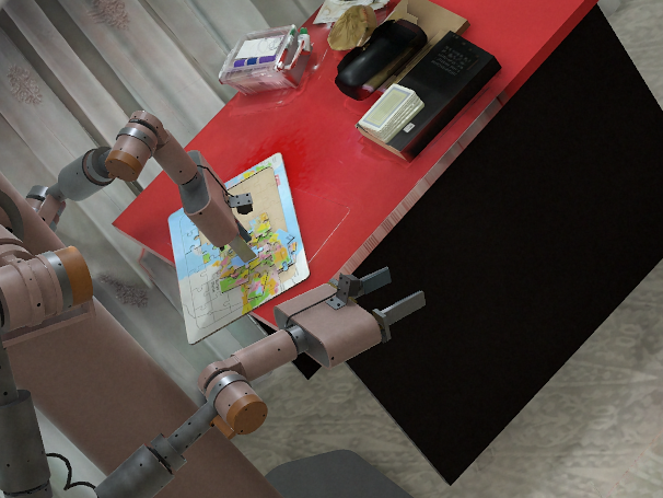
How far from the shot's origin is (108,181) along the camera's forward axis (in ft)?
10.427

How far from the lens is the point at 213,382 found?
2711mm

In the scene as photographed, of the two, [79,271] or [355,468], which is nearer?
[79,271]

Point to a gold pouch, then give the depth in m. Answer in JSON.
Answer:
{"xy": [355, 26], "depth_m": 3.494}

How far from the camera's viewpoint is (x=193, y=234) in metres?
3.407

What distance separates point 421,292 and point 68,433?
63.9 cm

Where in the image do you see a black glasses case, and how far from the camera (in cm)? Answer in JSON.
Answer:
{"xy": [397, 49], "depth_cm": 336.6}

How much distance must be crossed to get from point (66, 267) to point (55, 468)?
1270 millimetres

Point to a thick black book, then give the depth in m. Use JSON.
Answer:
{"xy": [451, 59], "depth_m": 3.309}

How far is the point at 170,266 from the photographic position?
370.9 centimetres

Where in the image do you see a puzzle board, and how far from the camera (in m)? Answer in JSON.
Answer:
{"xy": [193, 280], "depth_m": 3.328}

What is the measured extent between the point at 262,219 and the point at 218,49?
409mm

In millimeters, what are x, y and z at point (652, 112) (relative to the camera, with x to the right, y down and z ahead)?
(531, -226, 3455)

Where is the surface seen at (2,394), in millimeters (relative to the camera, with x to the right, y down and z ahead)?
(-405, 179, 2569)

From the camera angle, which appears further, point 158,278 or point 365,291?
point 158,278

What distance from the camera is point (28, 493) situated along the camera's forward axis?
103.47 inches

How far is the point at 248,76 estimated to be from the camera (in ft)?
11.518

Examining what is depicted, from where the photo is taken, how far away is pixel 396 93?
329.3cm

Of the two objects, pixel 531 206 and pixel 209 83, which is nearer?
pixel 531 206

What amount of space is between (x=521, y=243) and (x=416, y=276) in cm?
20.6

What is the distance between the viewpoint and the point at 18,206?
2.824 meters

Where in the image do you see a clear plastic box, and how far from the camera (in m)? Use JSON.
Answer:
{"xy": [285, 65], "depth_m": 3.498}
